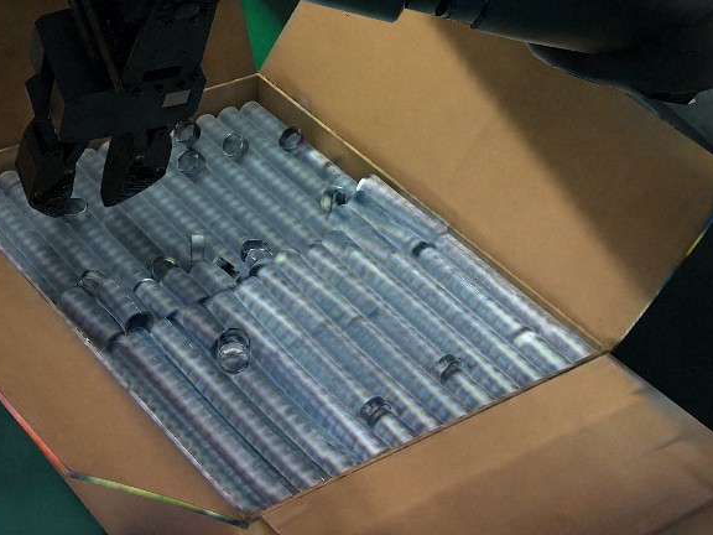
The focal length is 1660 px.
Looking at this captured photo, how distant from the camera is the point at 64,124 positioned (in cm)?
87.0

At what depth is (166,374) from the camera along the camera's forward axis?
35.22 inches

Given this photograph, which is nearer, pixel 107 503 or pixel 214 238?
pixel 107 503

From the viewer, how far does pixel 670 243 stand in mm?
924

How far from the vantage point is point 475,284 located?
0.981 m

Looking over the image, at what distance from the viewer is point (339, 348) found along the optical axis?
0.923 m

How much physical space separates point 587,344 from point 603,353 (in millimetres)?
15

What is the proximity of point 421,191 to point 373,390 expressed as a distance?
0.180 meters

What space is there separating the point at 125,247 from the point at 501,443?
0.284 meters

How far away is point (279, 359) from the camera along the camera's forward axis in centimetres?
91.1

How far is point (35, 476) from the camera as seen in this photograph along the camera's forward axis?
3.282 feet

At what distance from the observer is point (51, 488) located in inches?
39.10

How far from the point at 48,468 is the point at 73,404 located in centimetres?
22.4

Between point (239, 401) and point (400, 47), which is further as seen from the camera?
point (400, 47)

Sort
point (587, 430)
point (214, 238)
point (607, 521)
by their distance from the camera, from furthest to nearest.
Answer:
1. point (214, 238)
2. point (587, 430)
3. point (607, 521)

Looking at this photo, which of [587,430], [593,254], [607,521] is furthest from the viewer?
[593,254]

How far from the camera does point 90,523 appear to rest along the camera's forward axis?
3.192ft

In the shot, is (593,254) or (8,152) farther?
(8,152)

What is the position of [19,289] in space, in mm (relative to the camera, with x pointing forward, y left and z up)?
(921, 187, -12)

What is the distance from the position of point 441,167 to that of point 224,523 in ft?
0.994

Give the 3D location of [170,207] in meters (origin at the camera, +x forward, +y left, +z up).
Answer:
(1.042, 0.117, 0.038)

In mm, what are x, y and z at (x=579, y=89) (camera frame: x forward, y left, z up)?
(982, -132, 105)

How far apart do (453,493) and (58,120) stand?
0.926 feet
